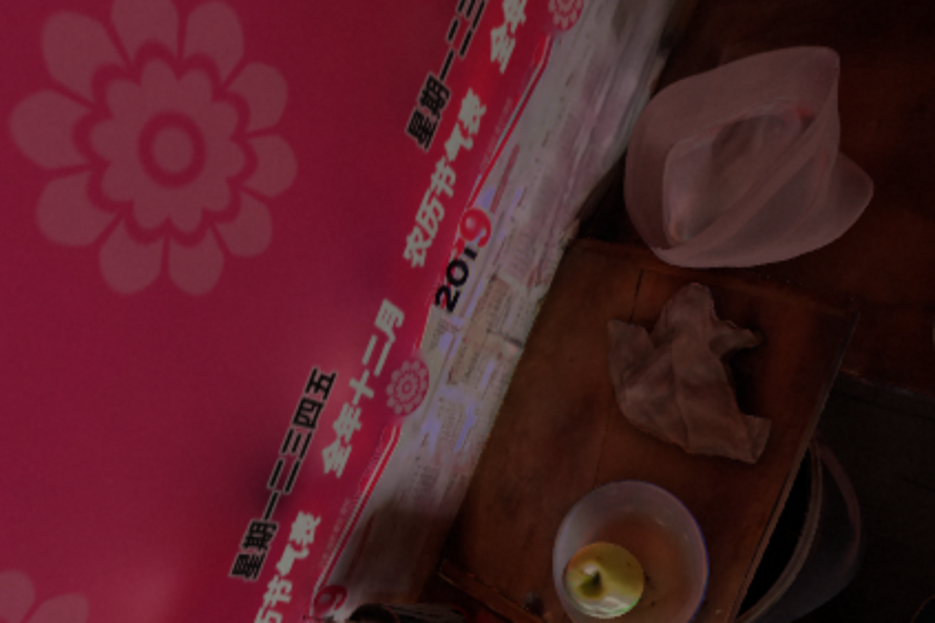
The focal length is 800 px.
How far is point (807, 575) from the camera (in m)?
0.993
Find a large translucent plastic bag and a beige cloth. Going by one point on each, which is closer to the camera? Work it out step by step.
Large translucent plastic bag: pixel (734, 184), depth: about 83.7 cm
Beige cloth: pixel (684, 354), depth: about 95.4 cm
Compare the depths: 83.7 < 95.4
Closer: large translucent plastic bag
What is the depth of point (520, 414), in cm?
112.1
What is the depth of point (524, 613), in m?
1.056
